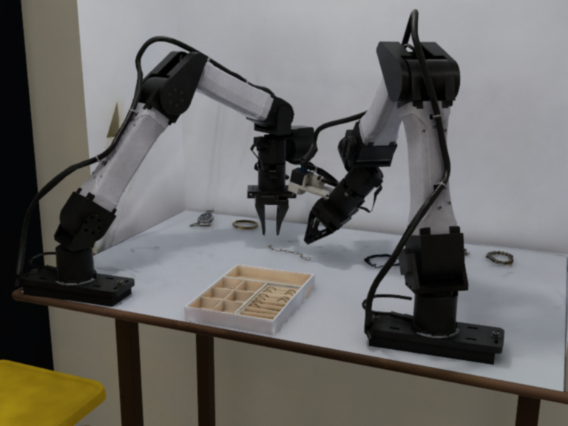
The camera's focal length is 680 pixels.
what is distance of the metal watch at (201, 221) to the camera
Answer in a sentence.
The metal watch at (201, 221) sits 161.7 cm from the camera.

Depth reading at the jewelry tray at (248, 285)? Answer in a sentence.
As far as I can tell, the jewelry tray at (248, 285) is 121.7 cm from the camera.

Tell me how far into the scene the surface at (440, 93) sits, measured from the camera. Answer in a sentence.
Relative to the camera, the surface at (440, 93) sits at a depth of 100.2 cm.

I'd like the distance from the camera to the surface at (119, 178). Answer in a sentence.
As far as I can tell, the surface at (119, 178) is 118.8 cm from the camera.

Where along the depth axis is the surface at (291, 309), counting from the camera? Answer in a sentence.
The image puts the surface at (291, 309) at a depth of 112.7 cm.

